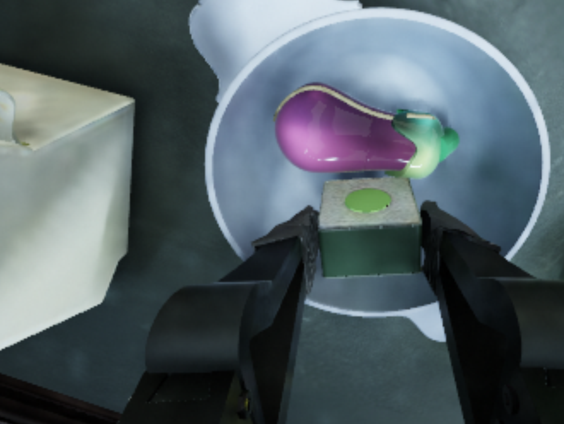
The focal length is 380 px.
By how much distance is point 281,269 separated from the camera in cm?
11.1

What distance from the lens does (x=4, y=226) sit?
13.8 cm

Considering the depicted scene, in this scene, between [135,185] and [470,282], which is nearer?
[470,282]

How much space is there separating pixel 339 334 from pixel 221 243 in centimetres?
9.4

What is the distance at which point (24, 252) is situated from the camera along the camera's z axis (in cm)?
15.3

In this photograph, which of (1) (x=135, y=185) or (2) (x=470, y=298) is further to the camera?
(1) (x=135, y=185)

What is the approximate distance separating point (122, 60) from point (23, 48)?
0.043 metres

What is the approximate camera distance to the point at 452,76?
0.451ft

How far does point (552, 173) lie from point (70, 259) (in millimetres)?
224

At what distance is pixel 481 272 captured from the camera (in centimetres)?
9.4

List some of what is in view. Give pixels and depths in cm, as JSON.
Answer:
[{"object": "dark green block", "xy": [392, 240], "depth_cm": 13.2}, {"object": "purple eggplant", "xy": [342, 137], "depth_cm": 14.2}]

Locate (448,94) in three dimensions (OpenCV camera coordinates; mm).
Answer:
(75, -52, 149)

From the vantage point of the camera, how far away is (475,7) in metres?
0.136

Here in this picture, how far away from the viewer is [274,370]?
0.121 meters

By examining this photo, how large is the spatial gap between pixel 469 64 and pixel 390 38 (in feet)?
0.105

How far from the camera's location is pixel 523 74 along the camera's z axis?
14.6cm

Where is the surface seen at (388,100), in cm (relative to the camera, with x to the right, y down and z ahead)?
(5.1, -5.3, 16.2)
